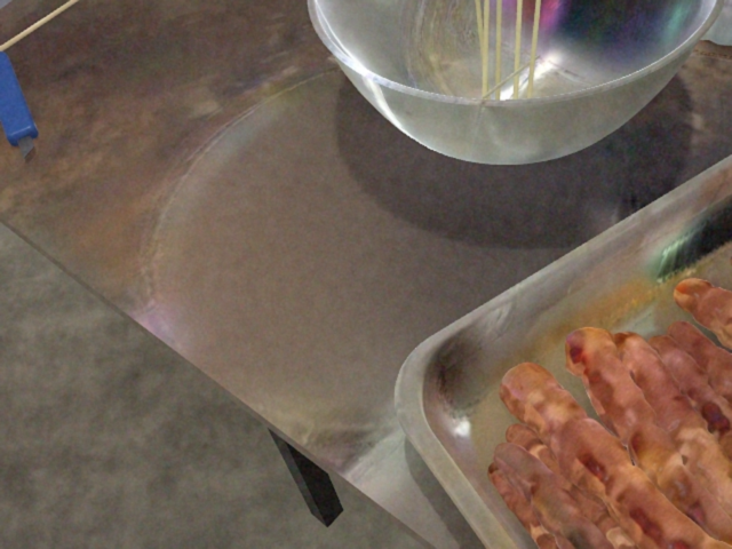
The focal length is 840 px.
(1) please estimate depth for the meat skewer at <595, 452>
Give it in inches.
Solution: approximately 14.8 inches
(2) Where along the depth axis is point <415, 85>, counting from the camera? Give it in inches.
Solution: approximately 23.1 inches
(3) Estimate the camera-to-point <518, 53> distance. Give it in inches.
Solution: approximately 21.4 inches
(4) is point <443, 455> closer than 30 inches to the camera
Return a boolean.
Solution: true
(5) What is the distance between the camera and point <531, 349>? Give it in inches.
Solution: approximately 17.6 inches
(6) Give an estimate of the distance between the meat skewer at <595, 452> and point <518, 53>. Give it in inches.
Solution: approximately 10.9 inches
